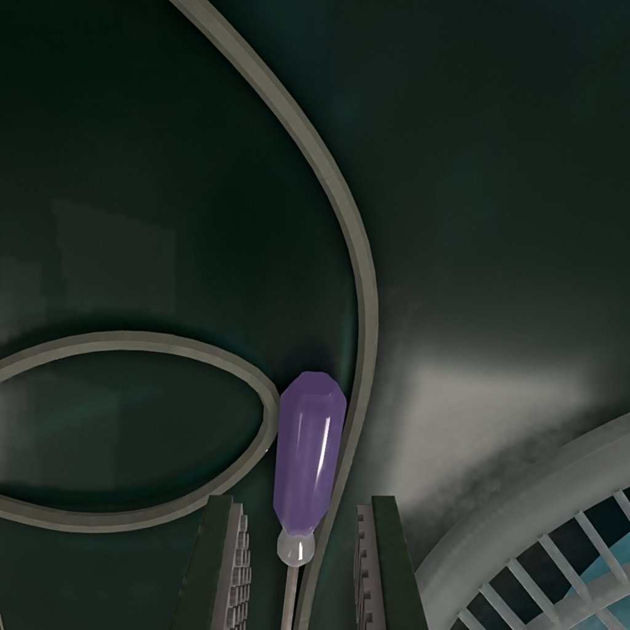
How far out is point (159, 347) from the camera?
0.456 ft

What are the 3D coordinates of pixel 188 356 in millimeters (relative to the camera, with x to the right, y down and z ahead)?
(-30, 10, 141)

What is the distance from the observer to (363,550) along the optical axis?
109 mm

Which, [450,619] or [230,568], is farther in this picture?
[450,619]

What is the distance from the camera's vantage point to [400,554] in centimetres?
10.7

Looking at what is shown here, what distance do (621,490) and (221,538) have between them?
0.09 metres

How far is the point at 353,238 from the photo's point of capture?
0.423 ft

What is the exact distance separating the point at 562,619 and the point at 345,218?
107 millimetres

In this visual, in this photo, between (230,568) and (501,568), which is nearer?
(230,568)

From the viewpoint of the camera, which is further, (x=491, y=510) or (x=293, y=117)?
(x=491, y=510)

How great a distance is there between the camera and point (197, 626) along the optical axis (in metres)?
0.09

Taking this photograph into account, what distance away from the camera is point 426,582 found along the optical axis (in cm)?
15.5

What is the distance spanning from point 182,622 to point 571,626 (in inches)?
3.74

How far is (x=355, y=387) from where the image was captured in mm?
149

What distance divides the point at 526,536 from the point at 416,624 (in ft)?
0.20

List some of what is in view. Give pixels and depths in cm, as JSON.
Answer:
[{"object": "purple handled screwdriver", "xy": [298, 444], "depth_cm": 14.2}, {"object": "gray power cord", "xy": [269, 87], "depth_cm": 11.4}]

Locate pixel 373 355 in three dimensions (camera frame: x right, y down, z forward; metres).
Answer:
(0.014, 0.010, 0.143)

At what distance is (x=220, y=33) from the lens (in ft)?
0.36
